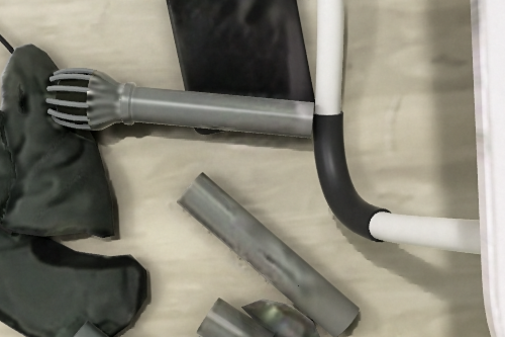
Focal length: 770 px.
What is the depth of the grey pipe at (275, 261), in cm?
47.0
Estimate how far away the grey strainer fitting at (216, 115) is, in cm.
44.8
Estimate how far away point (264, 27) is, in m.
0.465
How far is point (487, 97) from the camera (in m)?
0.228
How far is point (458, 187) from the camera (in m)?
0.487
